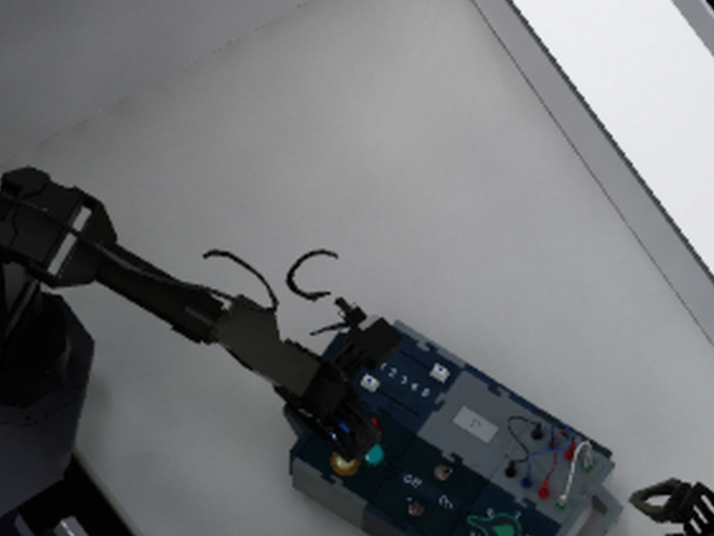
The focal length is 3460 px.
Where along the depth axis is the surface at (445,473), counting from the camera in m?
approximately 3.98 meters
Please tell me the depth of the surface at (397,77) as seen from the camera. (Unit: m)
approximately 4.29 meters
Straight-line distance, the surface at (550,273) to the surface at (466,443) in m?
approximately 0.29 meters
